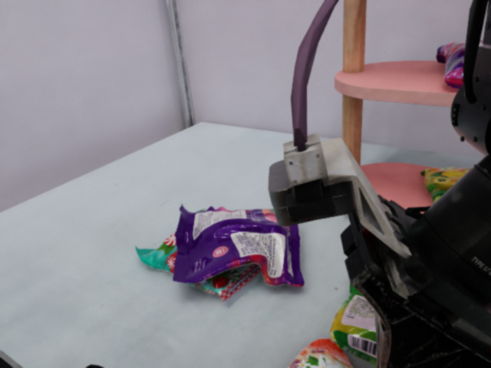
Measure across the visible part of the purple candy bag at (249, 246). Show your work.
Physical span ~ 15.1 cm
Opposite edges: (176, 242), (299, 249)
Span in the image = sqrt((299 - 176)**2 + (249 - 242)**2) = 123 px
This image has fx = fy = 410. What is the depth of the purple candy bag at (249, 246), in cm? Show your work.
Depth = focal length * physical span / span in the image = 410 * 15.1 / 123 = 50.3 cm
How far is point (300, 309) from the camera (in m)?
0.433
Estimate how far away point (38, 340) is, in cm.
42.3
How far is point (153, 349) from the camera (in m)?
0.399
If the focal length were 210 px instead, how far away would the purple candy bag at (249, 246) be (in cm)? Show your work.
Depth = focal length * physical span / span in the image = 210 * 15.1 / 123 = 25.8 cm
